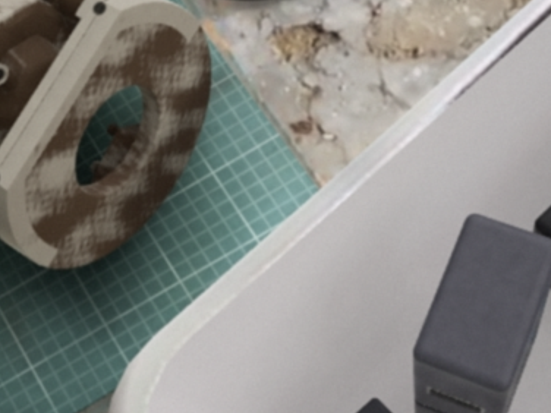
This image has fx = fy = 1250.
Camera distance of the grey adapter near [491, 333]? No need to be exact. Write numbers in words.
Answer:
Twenty-four centimetres
whats closer to the camera the point at [101, 129] or the point at [147, 371]
Answer:
The point at [147, 371]
Distance from camera: which is greater, the point at [116, 380] or the point at [258, 295]?
Answer:
The point at [116, 380]
What's the distance from my viewpoint to the point at [233, 298]? No need to be exact. Write numbers in words.
Answer:
Twenty-four centimetres
Give me the range from the camera to the point at [241, 309]. No need to be exact. Write numbers in words.
Answer:
Twenty-four centimetres
What's the range from the camera to the point at [161, 167]? No need to be exact. Write numbers in words.
Answer:
Seventy-nine centimetres
Please give distance of the point at [241, 309] from the grey adapter near [491, 333]. No need to be exact. Write numbers in words.
Answer:
Five centimetres
The point at [116, 380] from the point at [233, 298], distance? No need to be exact. Write numbers in words.
Answer:
Fifty-five centimetres
